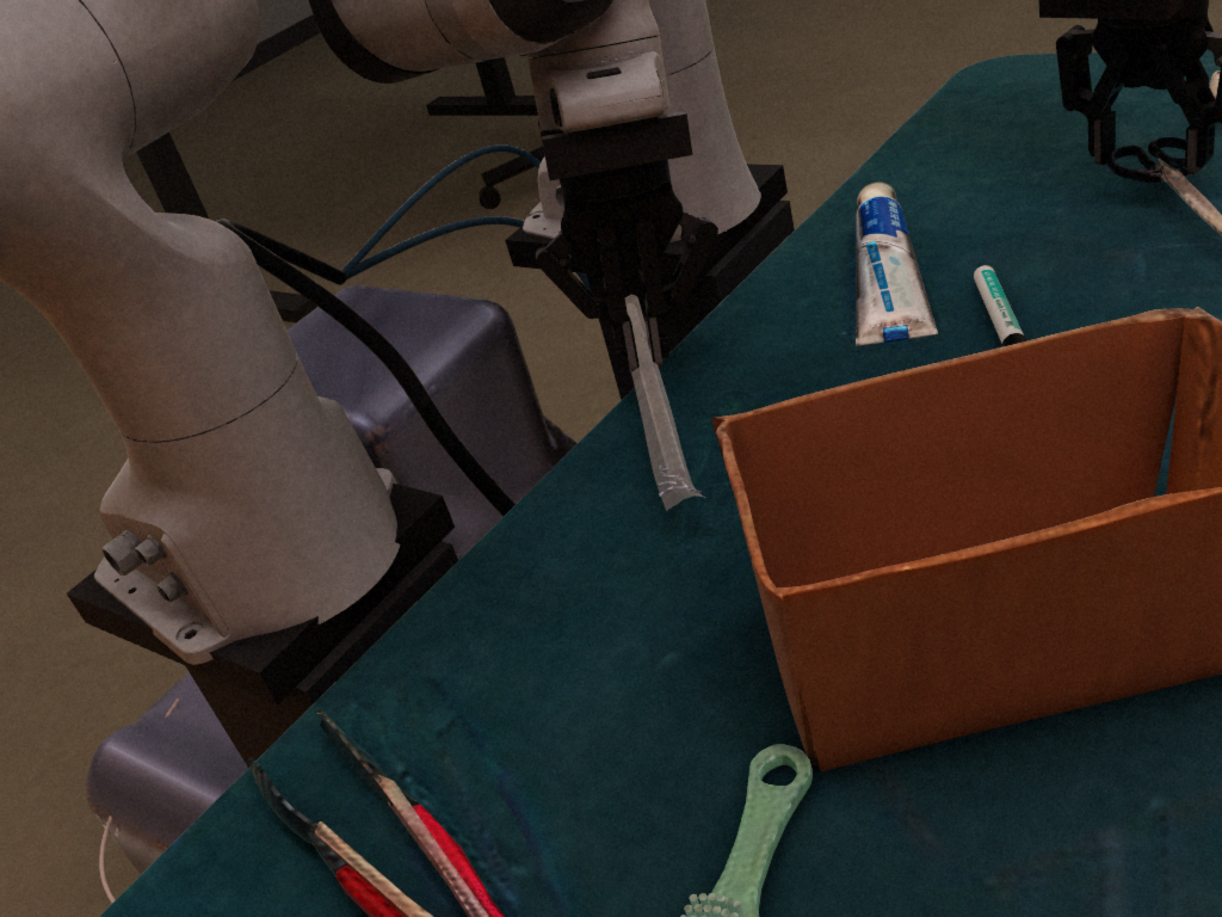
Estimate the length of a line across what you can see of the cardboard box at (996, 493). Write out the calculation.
Actual span ≈ 17.8 cm
Endpoints: (963, 357), (1050, 715)
Span in the image = √((1050 − 963)² + (715 − 357)²) = 368 px
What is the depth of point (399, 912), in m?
0.550
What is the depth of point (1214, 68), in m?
1.114
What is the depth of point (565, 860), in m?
0.575
